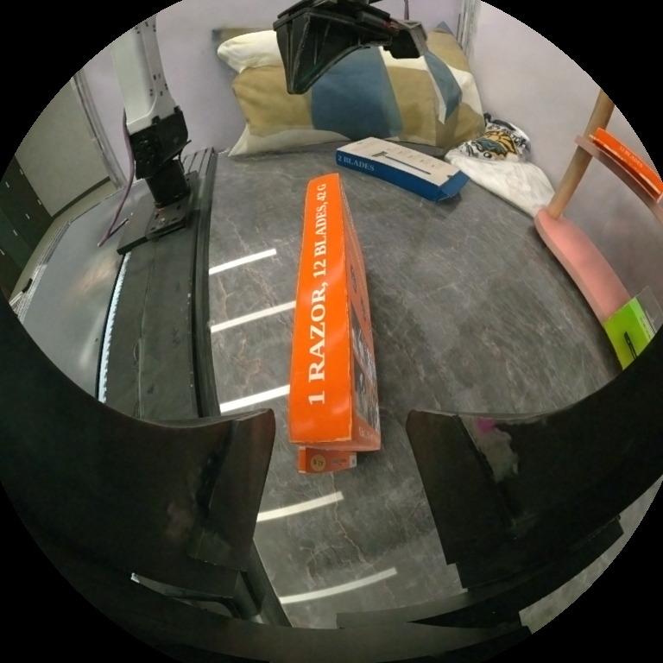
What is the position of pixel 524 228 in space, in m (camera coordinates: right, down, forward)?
(0.323, -0.173, 0.307)

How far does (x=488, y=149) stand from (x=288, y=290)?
1.725 ft

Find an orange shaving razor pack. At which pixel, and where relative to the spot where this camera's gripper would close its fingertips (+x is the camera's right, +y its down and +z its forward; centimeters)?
[335, 378], offset (-0.4, -1.6, -1.5)

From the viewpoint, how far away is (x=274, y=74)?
30.0 centimetres

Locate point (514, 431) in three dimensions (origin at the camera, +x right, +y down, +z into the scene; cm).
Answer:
(3.9, 2.1, 4.0)

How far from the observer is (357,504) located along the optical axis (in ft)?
0.479

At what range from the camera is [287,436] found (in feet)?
0.561

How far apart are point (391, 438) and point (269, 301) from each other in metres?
0.160

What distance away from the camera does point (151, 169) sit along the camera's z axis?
9.18 inches

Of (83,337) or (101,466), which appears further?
(83,337)

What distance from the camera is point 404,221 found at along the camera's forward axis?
0.954 ft

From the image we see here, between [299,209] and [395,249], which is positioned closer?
[395,249]

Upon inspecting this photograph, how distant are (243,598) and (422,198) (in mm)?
503

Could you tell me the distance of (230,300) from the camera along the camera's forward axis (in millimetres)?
231

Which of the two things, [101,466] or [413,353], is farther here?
[413,353]

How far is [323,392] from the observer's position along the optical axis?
85mm

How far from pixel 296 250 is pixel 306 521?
0.254 m

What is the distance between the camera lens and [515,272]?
25.3 centimetres
